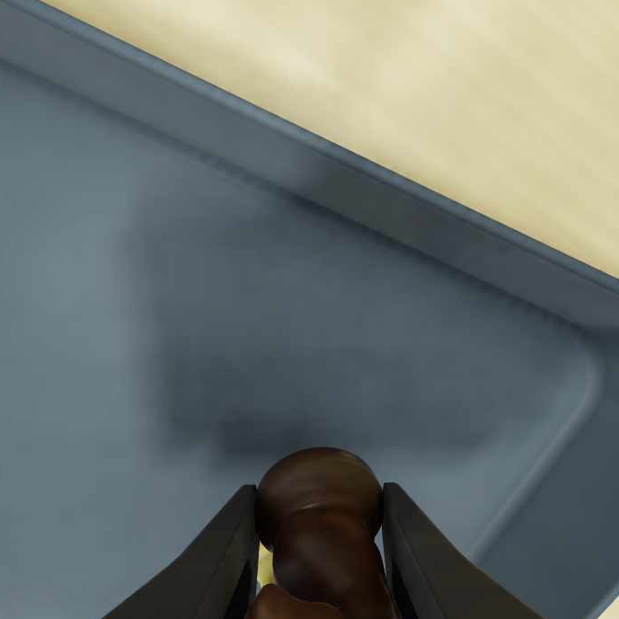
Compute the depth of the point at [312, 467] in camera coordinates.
0.103 m
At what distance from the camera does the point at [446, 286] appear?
0.127 m
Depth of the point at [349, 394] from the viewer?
0.139 m
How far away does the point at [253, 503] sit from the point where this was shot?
0.106 m
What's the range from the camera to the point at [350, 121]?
0.115 m
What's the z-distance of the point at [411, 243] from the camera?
0.119 m
